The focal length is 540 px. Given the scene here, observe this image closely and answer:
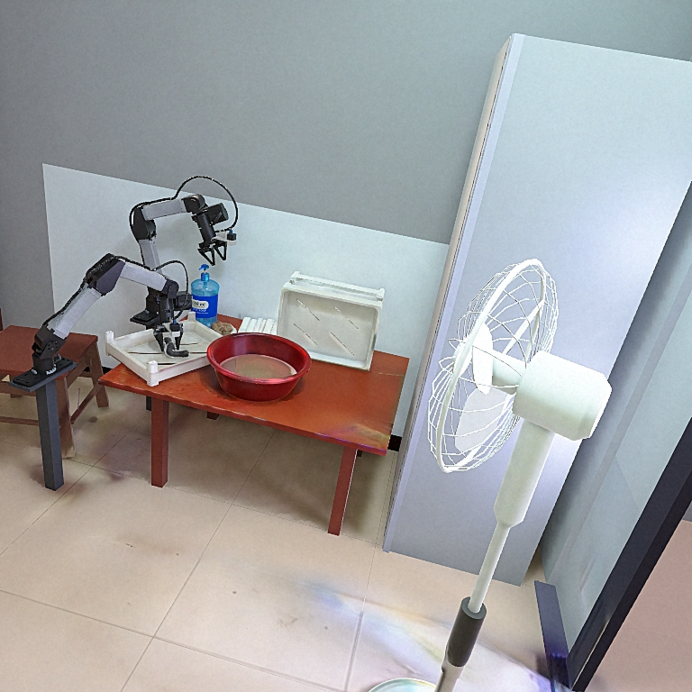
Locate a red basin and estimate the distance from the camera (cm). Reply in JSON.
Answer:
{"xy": [233, 357], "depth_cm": 205.5}

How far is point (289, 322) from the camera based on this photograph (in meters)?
2.208

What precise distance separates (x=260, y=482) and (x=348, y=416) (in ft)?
1.995

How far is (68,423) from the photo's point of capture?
2.135 meters

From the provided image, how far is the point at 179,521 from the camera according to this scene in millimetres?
1987

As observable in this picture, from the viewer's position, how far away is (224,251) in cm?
226.7

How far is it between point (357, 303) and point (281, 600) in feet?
3.531

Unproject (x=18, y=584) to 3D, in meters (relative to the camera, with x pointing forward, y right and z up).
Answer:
(1.655, -1.004, -0.730)

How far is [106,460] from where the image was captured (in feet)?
7.261

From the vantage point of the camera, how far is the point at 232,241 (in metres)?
2.173

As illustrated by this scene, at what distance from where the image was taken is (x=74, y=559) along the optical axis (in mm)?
1768

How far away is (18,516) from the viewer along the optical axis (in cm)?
188.5

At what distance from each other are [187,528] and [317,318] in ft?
3.139

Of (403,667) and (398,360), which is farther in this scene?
(398,360)

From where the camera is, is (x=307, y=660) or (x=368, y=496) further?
(x=368, y=496)

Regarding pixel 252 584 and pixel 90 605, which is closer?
pixel 90 605

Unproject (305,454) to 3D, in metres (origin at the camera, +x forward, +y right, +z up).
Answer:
(2.467, -0.187, -0.496)

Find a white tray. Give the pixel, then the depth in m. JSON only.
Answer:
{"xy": [317, 301], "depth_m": 2.153}

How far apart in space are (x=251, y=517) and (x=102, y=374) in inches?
39.21
